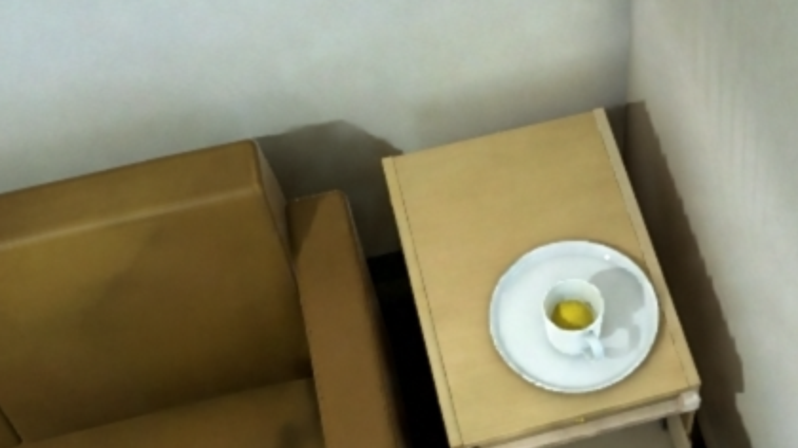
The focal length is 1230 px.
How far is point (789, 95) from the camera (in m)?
1.478
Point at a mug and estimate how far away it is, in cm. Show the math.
Pixel: (588, 291)
Opposite edges: (572, 279), (572, 354)
Span in pixels = 354 - 279 = 75 px
Real span ≈ 11.6 cm
Distance from the camera = focal length * real span / span in pixels = 1230 * 11.6 / 75 = 190.2 cm
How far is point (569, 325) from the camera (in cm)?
186.4
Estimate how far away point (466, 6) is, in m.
2.108
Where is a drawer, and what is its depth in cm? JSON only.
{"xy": [512, 445], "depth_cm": 188.2}
